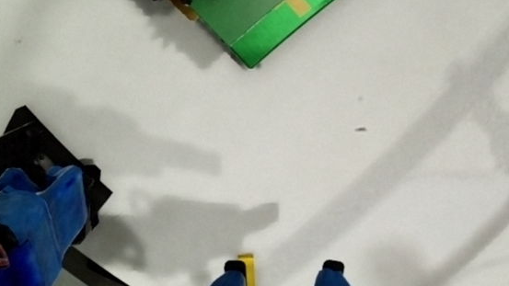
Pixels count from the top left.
Left or right: where is the surface at (135, 206) relative to the jaws?
Answer: Left.
What's the along-axis gap between the gripper tips and the surface at (135, 206)?
Answer: About 81 millimetres.
